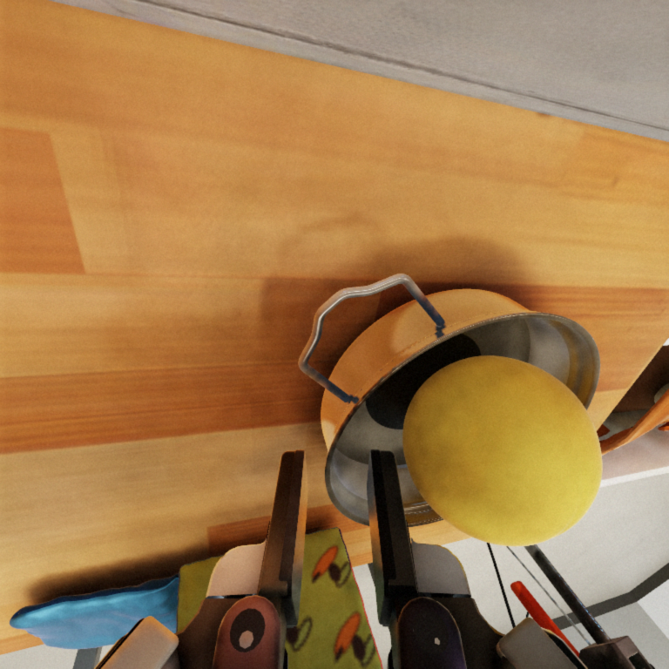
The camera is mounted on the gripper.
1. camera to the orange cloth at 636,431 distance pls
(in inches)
9.7 in
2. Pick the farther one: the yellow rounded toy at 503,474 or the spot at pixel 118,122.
the yellow rounded toy at 503,474
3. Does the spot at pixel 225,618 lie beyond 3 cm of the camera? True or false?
true
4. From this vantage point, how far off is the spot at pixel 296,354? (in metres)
0.112 m
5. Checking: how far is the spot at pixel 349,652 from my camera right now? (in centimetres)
12.9 cm
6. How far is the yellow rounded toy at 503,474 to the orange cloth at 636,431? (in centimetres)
23.9 cm
